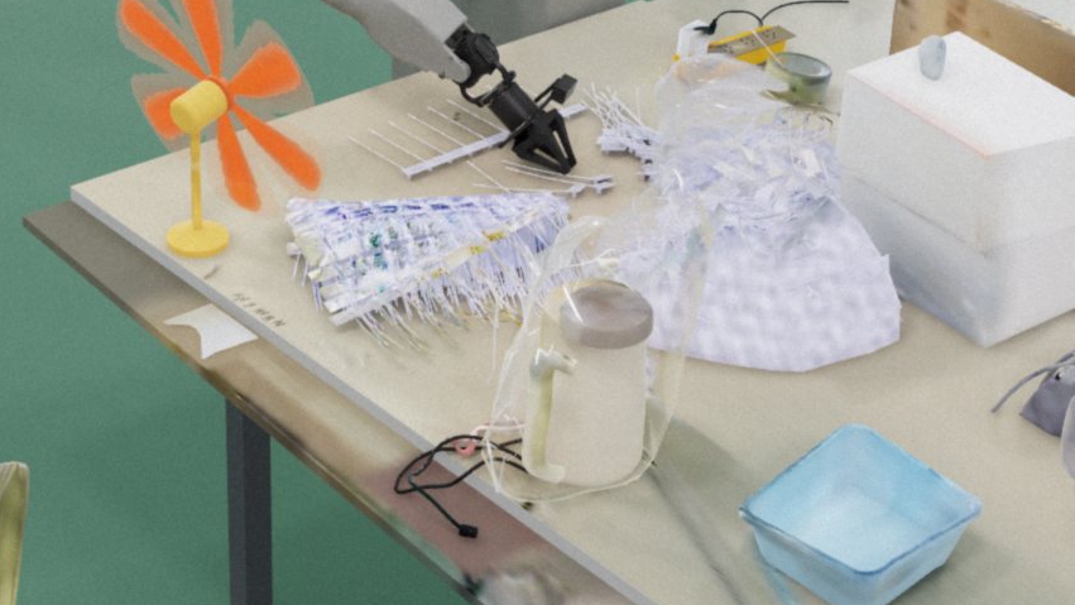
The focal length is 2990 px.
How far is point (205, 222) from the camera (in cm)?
432.4
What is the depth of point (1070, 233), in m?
4.125
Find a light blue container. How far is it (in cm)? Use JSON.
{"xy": [873, 543], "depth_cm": 372.1}
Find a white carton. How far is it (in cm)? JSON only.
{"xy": [1006, 187], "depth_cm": 402.2}
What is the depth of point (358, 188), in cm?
445.1
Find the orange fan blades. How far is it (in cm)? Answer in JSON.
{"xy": [268, 67], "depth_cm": 403.6}
